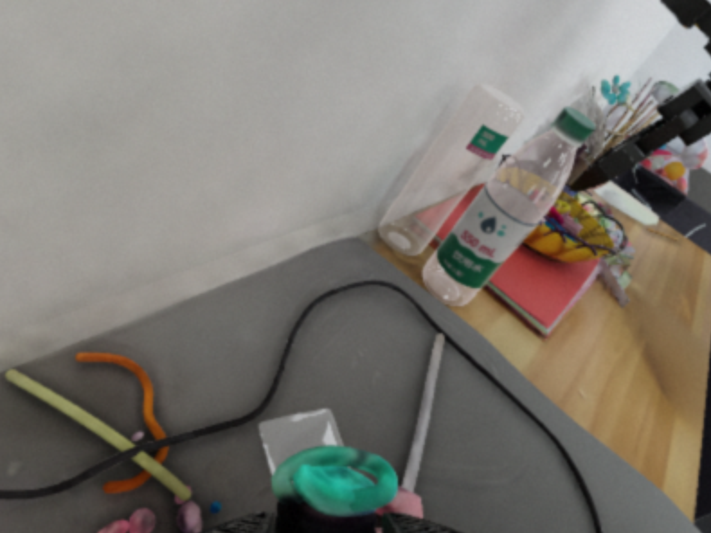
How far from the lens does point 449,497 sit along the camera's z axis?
358mm

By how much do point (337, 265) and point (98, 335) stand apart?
9.45 inches

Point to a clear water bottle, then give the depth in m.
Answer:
[504, 198], 0.482 m

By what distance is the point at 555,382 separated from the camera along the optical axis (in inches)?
21.68

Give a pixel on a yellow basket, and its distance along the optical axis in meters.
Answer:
(548, 242), 0.695 meters

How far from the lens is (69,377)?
0.298 meters

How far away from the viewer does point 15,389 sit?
0.914ft

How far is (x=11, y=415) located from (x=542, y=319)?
0.533m

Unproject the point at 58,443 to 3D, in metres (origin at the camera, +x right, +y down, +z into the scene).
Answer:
(-0.167, 0.099, 0.267)

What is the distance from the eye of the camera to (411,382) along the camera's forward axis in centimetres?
42.1

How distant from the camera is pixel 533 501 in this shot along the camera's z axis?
1.287ft

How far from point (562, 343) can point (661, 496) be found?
183 millimetres

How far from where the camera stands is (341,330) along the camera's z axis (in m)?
0.430

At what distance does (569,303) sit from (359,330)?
35.7cm

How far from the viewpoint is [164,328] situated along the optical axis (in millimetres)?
357

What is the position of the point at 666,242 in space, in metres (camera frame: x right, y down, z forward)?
(0.654, -0.051, 1.123)

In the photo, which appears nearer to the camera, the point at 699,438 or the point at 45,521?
the point at 45,521

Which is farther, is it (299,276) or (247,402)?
(299,276)

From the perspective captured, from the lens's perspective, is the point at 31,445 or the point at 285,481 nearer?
the point at 285,481
